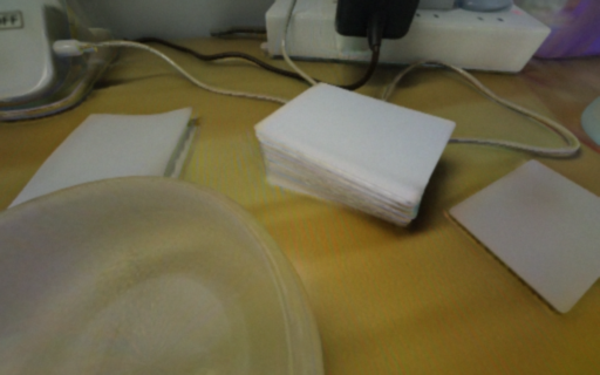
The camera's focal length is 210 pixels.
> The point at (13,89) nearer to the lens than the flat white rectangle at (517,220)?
no
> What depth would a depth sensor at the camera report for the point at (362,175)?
roughly 2.6 in
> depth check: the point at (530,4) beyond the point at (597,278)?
yes
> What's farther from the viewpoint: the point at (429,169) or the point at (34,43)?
the point at (34,43)
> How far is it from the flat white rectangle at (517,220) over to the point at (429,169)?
roughly 1.7 in
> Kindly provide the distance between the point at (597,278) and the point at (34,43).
roughly 10.2 in
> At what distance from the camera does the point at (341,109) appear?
roughly 3.4 in
